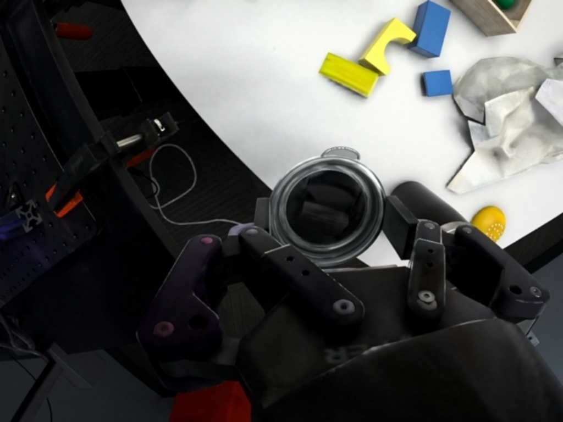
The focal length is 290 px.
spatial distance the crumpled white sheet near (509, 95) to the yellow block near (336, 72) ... 20 cm
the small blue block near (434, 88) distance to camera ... 27 cm
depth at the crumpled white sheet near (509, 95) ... 22 cm
